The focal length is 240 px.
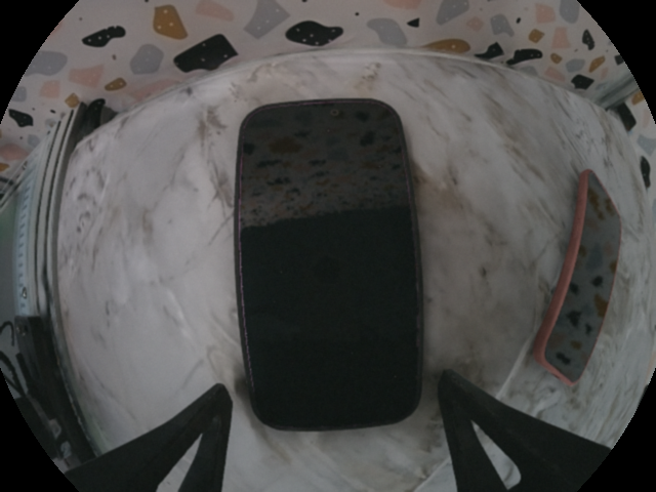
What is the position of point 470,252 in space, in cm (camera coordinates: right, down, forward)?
(6.9, 0.3, 10.3)

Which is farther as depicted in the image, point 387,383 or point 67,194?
point 67,194

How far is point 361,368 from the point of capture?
0.286ft

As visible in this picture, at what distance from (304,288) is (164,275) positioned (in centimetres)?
7.5

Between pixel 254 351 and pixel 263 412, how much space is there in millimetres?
30

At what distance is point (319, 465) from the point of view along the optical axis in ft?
0.296

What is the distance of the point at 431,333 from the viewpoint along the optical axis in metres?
0.099

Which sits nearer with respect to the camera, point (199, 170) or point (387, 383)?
point (387, 383)

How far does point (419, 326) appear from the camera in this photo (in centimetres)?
8.8

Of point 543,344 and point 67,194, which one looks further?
point 67,194

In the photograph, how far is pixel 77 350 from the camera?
0.096 m

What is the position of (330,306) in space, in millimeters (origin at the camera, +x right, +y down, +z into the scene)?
(1, 23, 89)

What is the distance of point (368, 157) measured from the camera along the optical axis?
9.5 centimetres

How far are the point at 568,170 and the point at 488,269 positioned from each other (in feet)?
0.393

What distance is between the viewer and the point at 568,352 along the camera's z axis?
86mm

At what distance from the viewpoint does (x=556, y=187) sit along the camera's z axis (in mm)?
107

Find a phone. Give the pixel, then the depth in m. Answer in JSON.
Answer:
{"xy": [599, 259], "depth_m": 0.091}

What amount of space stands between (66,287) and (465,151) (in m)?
0.283
